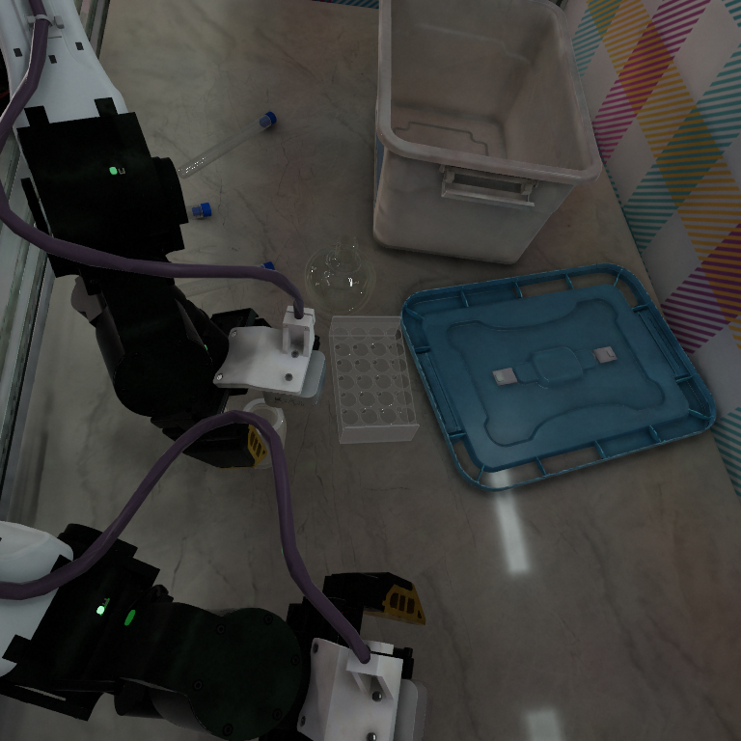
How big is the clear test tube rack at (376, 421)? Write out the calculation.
True size ≈ 13.6 cm
Edges: (367, 316), (380, 441)
Size in pixels = √((380 - 367)² + (441 - 316)²) = 126 px
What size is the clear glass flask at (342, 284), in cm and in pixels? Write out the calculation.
True size ≈ 7.8 cm
Edges: (320, 248), (359, 310)
Size in pixels = √((359 - 320)² + (310 - 248)²) = 73 px
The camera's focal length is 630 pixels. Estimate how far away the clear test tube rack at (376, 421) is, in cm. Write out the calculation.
Distance from the camera = focal length × true size / size in pixels = 630 × 13.6 / 126 = 68.0 cm
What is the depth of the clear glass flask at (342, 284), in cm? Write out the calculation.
Distance from the camera = focal length × true size / size in pixels = 630 × 7.8 / 73 = 67.3 cm
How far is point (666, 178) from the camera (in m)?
0.822
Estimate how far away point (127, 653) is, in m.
0.305
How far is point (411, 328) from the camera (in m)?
0.717
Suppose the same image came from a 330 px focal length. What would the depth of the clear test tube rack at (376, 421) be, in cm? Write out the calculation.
Distance from the camera = focal length × true size / size in pixels = 330 × 13.6 / 126 = 35.6 cm
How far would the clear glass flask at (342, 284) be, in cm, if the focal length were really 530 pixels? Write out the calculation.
Distance from the camera = focal length × true size / size in pixels = 530 × 7.8 / 73 = 56.6 cm
